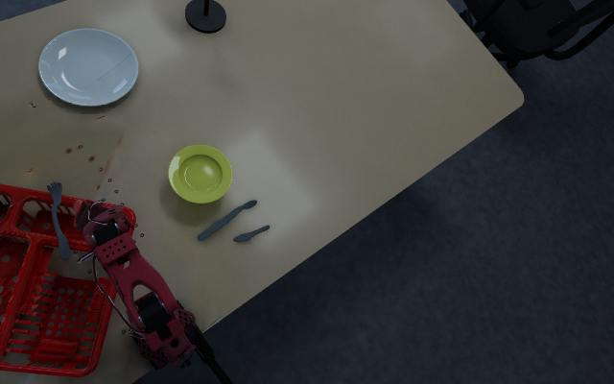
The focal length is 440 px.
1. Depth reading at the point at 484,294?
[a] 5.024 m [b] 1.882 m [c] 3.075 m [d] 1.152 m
[b] 1.882 m
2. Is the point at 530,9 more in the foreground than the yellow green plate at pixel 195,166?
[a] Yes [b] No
[b] No
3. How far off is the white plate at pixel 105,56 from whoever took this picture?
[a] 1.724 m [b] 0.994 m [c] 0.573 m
[b] 0.994 m
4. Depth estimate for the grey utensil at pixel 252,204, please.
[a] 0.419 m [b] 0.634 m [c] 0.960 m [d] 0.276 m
[c] 0.960 m
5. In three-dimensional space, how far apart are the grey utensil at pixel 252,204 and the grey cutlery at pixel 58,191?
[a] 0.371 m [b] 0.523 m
[a] 0.371 m
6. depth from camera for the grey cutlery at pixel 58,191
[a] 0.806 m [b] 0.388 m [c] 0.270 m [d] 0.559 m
[a] 0.806 m
